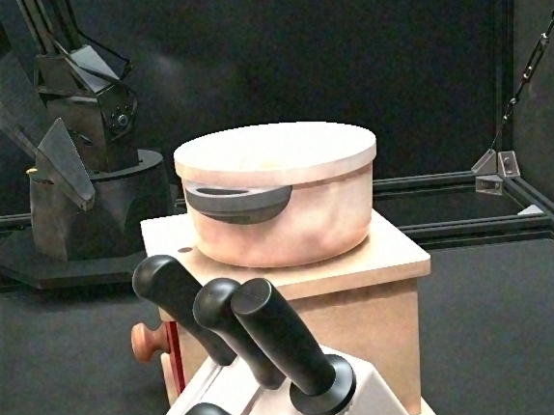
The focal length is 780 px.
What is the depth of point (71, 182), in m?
0.278
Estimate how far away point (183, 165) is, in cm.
41.8
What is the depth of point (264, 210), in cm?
39.2
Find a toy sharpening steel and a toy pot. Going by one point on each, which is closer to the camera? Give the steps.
Toy sharpening steel: at (292, 346), depth: about 24.0 cm
Toy pot: at (274, 229), depth: about 40.7 cm
Compare the depths: 24.0 < 40.7
Answer: toy sharpening steel
